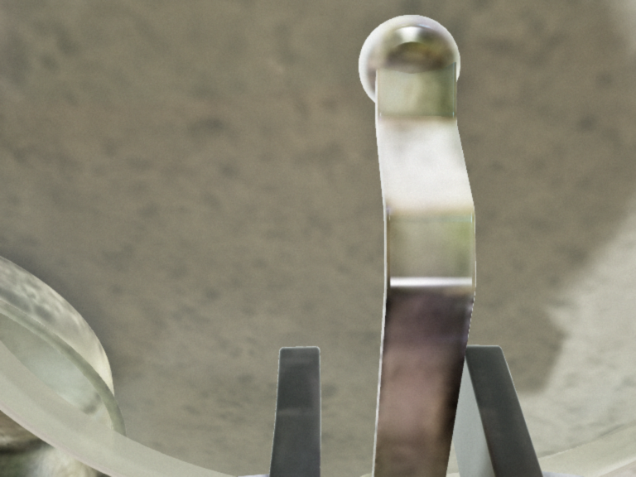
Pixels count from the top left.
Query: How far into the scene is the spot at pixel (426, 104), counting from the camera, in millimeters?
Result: The camera is 108 mm from the spot at pixel (426, 104).
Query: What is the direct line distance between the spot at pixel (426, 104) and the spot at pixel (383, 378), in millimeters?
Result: Approximately 43 mm.
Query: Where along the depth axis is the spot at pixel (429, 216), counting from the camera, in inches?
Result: Looks like 3.8 in.
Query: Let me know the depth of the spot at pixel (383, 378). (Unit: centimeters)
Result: Roughly 10.5 cm from the viewpoint.
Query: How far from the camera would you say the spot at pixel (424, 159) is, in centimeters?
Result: That's 10.3 cm.
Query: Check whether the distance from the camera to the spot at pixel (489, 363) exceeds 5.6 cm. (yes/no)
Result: yes
